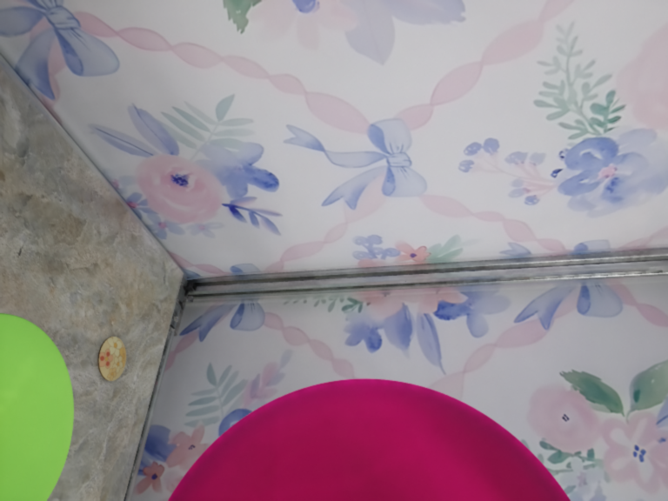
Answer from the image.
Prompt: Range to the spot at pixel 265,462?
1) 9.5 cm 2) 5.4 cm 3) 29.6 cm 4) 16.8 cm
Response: 1

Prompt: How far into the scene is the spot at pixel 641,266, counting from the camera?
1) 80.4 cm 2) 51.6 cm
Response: 1

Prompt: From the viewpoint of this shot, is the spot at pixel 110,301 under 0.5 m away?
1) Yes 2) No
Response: 2

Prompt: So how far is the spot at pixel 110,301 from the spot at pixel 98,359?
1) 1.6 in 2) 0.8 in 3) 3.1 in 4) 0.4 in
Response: 3

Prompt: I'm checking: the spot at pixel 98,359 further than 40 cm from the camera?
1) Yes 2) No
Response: 1

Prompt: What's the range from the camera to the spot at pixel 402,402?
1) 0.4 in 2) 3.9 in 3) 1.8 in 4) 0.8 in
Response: 2

